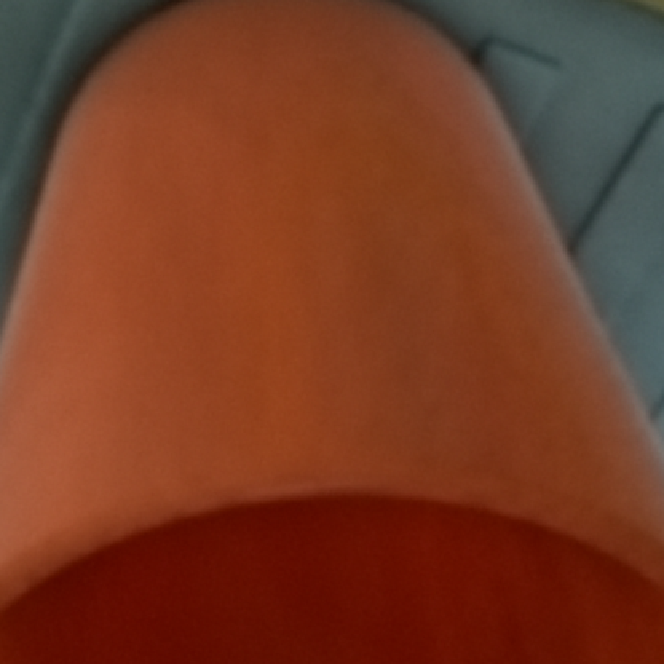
Prompt: Along the viewing direction, how far away is the orange cup near <289, 524> (mm)? Return JSON.
Response: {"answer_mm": 121}

Prompt: For the point at <262, 436> and the point at <114, 232>, whose distance to the camera is larger? Return JSON.
Response: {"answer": "point at <114, 232>"}

Prompt: What distance separates the point at <101, 487> from the camera (mm)? Return JSON.
Response: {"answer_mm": 72}

Prompt: Compute the norm of the vector from the point at <168, 307> to the orange cup near <289, 524>. Measure in mm. Return JSON.
Response: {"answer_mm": 41}

Prompt: Depth of the point at <126, 249> from the viewer (mm)? Return JSON.
Response: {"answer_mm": 90}

Prompt: distance camera the point at <278, 458>
Measure in mm. Return JSON.
Response: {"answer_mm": 70}

